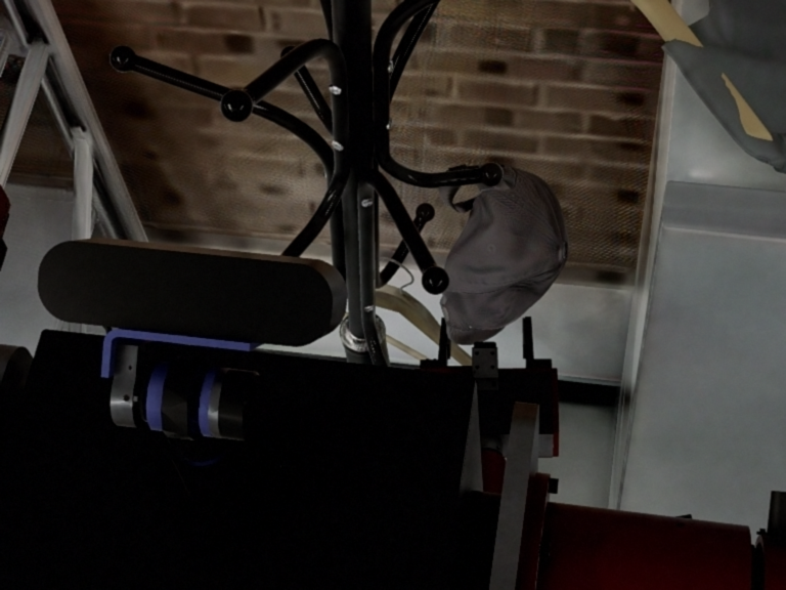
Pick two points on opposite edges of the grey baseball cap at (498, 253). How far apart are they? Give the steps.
Physical size ≈ 11.4 cm
Opposite edges: (448, 254), (567, 253)
Size in pixels = √((567 - 448)² + (254 - 253)²) = 119 px
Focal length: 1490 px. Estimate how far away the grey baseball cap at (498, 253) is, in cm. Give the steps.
Distance = focal length × physical size / size in pixels = 1490 × 11.4 / 119 = 142.7 cm
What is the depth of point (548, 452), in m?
1.517
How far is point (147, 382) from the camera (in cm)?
79.0
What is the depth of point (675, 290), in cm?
123.2
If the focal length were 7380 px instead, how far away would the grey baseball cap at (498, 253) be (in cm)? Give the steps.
Distance = focal length × physical size / size in pixels = 7380 × 11.4 / 119 = 707.0 cm
